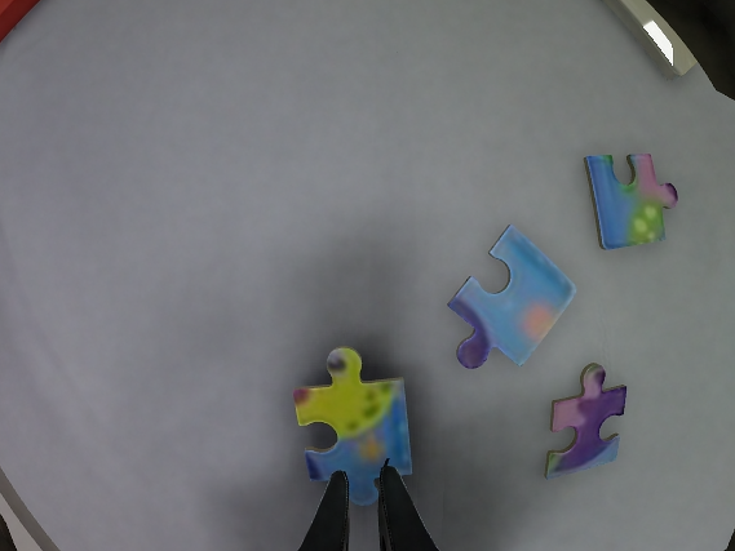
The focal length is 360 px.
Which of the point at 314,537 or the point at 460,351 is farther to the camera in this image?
the point at 460,351

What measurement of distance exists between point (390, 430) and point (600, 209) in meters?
0.090

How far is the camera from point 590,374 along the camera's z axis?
0.320 ft

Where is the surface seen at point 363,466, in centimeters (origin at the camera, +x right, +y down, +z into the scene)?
(-0.1, 5.3, 9.2)

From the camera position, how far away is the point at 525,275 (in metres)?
0.097

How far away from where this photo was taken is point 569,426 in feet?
0.324

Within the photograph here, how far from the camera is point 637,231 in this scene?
95 mm

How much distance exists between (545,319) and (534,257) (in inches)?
0.73

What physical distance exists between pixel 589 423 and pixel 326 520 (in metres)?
0.089

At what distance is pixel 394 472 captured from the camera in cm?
8.5

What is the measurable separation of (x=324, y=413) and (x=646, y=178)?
0.125 metres

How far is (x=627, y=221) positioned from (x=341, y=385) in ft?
0.330

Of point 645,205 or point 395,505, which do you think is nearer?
point 395,505

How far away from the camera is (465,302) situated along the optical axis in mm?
98

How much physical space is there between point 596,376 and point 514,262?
47 mm

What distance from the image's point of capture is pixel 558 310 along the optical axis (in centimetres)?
9.7

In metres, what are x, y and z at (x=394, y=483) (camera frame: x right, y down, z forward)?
(0.007, 0.052, 0.080)

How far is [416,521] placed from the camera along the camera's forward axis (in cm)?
6.5

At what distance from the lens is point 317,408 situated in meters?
0.092

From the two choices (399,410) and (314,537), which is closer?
(314,537)

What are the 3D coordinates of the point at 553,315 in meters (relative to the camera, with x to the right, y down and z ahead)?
(0.055, 0.011, 0.097)
